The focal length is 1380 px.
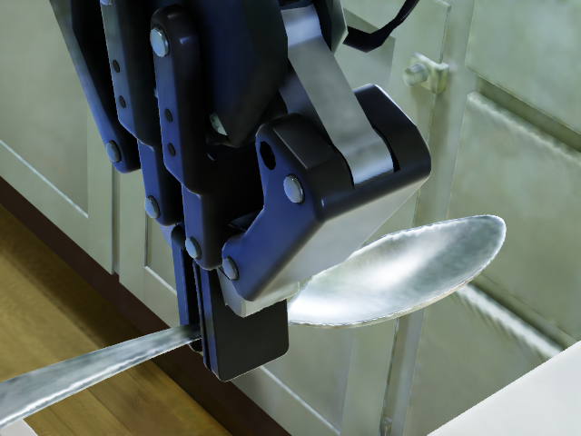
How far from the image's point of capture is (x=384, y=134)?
259 millimetres

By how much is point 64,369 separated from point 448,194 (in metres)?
0.83

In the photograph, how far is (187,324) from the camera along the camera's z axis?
34.5cm

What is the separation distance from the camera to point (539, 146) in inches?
40.33

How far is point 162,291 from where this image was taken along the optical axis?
155.4 cm

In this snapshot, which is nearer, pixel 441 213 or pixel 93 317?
pixel 441 213

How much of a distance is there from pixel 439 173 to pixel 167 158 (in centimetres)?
85.4

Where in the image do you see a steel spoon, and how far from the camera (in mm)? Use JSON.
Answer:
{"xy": [334, 295], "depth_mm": 374}

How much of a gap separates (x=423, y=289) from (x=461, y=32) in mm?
712

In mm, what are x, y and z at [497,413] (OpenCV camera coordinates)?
(63, 60, 419)

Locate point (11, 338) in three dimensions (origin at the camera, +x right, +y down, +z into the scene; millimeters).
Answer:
(-362, 156, 1783)

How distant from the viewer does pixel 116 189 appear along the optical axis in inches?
61.91

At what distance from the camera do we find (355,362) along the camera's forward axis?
1.31m

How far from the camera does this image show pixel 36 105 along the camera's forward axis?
1652mm

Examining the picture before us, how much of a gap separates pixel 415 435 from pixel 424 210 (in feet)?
0.74

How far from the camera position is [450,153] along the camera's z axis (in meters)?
1.12

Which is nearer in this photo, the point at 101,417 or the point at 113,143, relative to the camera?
the point at 113,143
